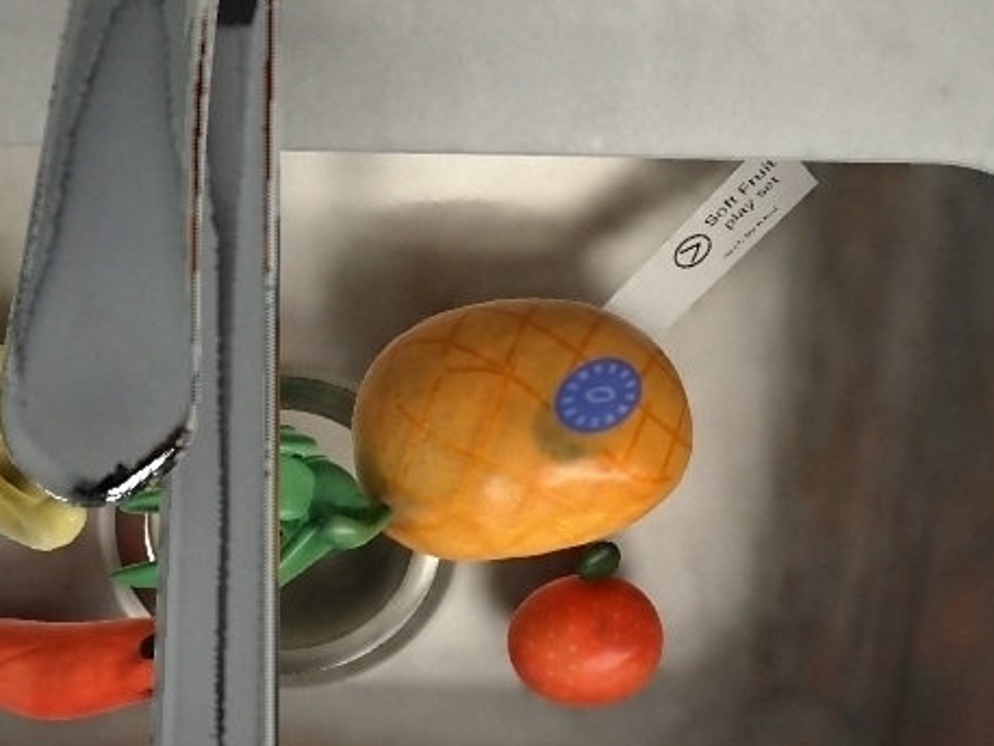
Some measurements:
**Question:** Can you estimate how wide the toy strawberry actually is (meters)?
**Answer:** 0.048 metres.

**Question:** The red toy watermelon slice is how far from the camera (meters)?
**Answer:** 0.482 metres.

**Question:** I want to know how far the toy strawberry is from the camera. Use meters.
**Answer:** 0.489 metres.

